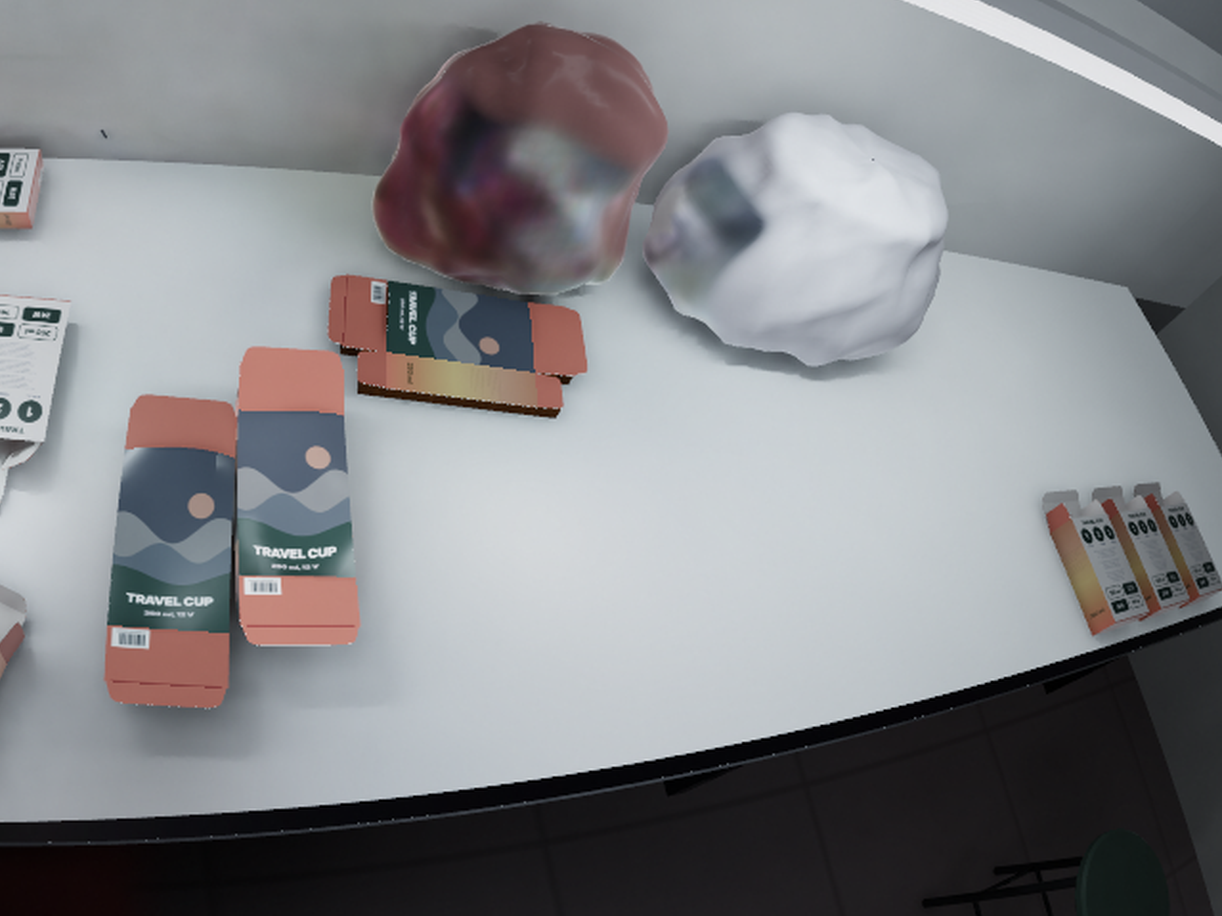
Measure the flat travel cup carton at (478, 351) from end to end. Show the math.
Real size ≈ 33.2 cm
Opposite edges: (327, 330), (586, 367)
Apparent size = √((586 - 327)² + (367 - 330)²) = 262 px
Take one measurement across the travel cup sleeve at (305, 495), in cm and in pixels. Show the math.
Real size ≈ 11.8 cm
Opposite edges: (235, 495), (349, 495)
Apparent size = 349 - 235 = 114 px
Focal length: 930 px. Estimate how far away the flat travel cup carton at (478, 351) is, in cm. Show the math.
Depth = focal length · real size / apparent size = 930 · 33.2 / 262 = 117.8 cm
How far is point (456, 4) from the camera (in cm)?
107.7
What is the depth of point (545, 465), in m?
1.116
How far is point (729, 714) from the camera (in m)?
1.009
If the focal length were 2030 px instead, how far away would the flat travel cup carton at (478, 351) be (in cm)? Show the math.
Depth = focal length · real size / apparent size = 2030 · 33.2 / 262 = 257.2 cm
